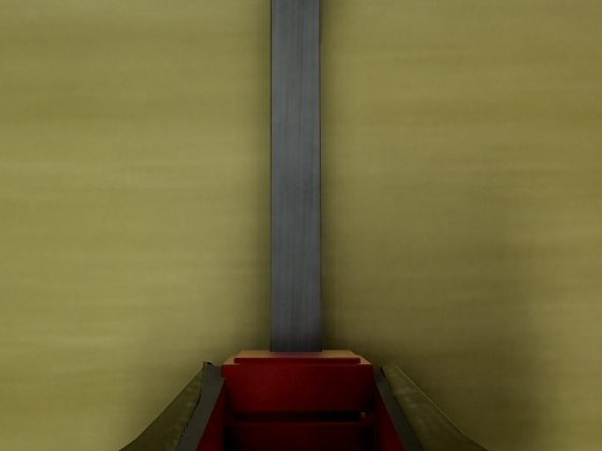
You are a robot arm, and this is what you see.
Question: Please give distance of the spot at column 205, row 371 from the spot at column 251, row 324. Use centimetres. Round it. Don't use digits.
Answer: Two centimetres.

Question: Let me know the depth of the spot at column 251, row 324. Use centimetres. Round it. Don't use digits.
Answer: Sixteen centimetres.

Question: Which one is closer to the lens, the spot at column 205, row 371 or the spot at column 140, row 355, in this image?
Answer: The spot at column 205, row 371.

Question: The spot at column 53, row 218 and the spot at column 221, row 72: distance? Use centimetres. Round it. Don't use digits.
Answer: Five centimetres.

Question: Please report the distance between the lens and the spot at column 53, row 218. Use centimetres. Round it. Don't use digits.
Answer: Sixteen centimetres.

Question: Distance of the spot at column 90, row 366 from the lens? Use centimetres. Round it. Don't use digits.
Answer: Sixteen centimetres.

Question: Checking: how far is the spot at column 90, row 366 from the spot at column 140, row 355? Use centimetres. Round it. Don't use digits.
Answer: One centimetre.

Question: Checking: how far is the spot at column 287, row 274 from my camera right now? Use centimetres. Round it. Don't use digits.
Answer: Fifteen centimetres.

